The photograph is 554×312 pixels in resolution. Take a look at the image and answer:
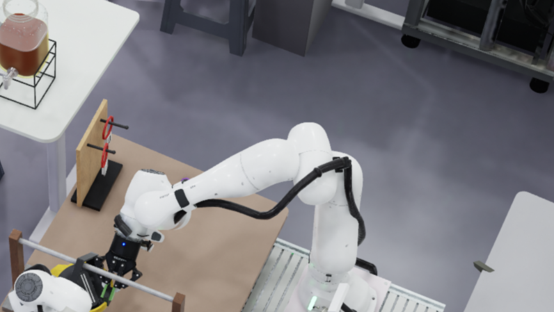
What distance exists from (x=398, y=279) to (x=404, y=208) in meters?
0.303

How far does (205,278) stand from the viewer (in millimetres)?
4363

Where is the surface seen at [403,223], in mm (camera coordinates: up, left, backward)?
(-239, -452, -5607)

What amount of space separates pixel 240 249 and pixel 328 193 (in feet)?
2.001

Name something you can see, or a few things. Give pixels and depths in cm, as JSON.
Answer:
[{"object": "upright wooden board", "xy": [90, 143], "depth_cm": 432.5}, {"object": "glass drink dispenser", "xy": [19, 20], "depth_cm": 437.6}, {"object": "rack", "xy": [180, 311], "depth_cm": 401.0}]

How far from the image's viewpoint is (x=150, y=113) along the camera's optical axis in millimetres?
5795

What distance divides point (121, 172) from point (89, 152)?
0.708 feet

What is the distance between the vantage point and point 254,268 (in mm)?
4398

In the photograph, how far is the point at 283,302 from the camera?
4.484m

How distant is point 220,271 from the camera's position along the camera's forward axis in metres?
4.381

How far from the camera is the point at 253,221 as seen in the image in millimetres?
4489

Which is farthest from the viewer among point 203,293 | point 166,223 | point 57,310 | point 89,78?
point 89,78

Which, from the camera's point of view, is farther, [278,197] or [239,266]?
[278,197]

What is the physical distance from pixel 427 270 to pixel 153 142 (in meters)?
1.096

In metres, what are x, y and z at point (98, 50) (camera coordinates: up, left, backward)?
(0.322, 0.545, -4.791)

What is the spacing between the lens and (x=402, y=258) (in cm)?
551.8

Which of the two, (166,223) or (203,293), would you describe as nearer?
(166,223)

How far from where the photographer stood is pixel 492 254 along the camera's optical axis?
15.274 feet
